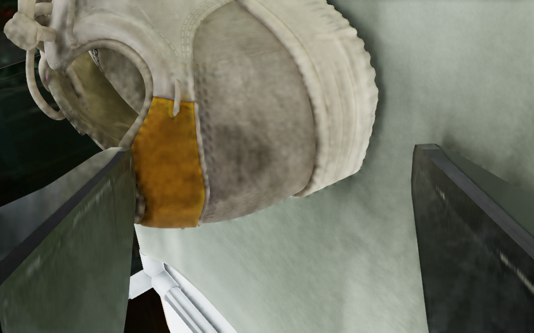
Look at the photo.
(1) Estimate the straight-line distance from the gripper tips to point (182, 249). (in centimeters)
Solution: 24.9 centimeters
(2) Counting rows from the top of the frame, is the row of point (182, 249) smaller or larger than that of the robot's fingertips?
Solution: Larger
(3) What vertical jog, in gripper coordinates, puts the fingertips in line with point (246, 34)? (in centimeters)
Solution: 3.3 centimeters up
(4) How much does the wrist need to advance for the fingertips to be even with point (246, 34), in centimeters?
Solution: 3.3 centimeters
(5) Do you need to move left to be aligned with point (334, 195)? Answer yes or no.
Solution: No
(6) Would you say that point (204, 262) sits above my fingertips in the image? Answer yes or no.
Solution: No
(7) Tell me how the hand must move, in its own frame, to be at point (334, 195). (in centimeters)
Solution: 2.1 centimeters right / 2.6 centimeters down / 7.3 centimeters forward
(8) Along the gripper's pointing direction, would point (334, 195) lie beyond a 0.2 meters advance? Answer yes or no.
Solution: No
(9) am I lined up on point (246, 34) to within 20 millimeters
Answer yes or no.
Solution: No
